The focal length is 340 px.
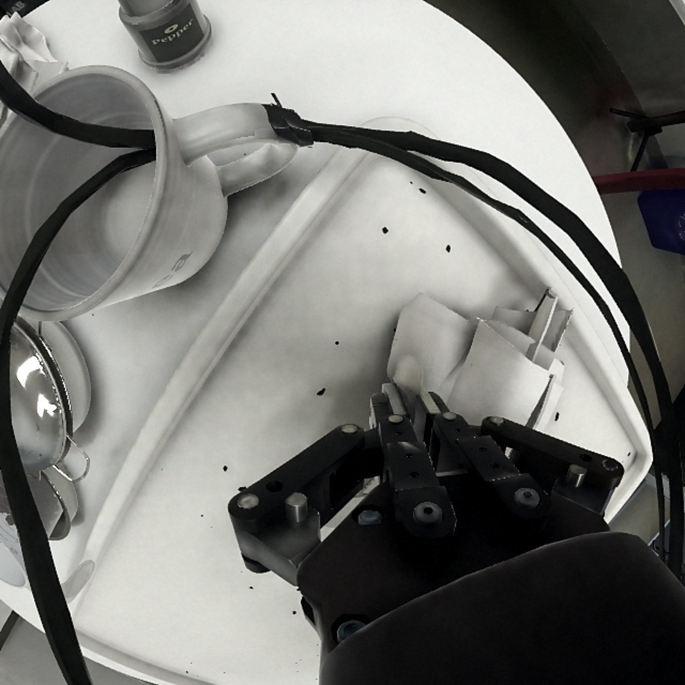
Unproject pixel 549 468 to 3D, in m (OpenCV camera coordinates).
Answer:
(0.071, 0.043, 0.096)

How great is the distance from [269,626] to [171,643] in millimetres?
145

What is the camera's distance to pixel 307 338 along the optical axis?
0.594 ft

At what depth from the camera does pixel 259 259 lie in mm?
141

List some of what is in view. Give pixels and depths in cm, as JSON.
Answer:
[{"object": "small grey shaker", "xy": [155, 40], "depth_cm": 10.1}]

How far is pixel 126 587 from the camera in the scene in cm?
21.4

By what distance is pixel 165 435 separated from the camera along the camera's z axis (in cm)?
16.0

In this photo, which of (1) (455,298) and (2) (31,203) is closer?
(2) (31,203)

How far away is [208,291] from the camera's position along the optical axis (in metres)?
0.171

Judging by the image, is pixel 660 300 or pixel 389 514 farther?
pixel 660 300

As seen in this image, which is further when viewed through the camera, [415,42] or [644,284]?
[644,284]

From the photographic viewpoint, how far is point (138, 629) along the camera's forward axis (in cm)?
23.5

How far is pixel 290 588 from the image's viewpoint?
0.233m

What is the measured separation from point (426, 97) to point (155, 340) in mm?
213

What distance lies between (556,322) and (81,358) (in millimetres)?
281

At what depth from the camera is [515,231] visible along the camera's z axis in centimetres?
15.7

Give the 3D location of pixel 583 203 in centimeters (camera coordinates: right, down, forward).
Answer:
(17.9, -10.3, 19.1)

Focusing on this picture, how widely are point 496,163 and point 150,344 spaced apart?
187mm
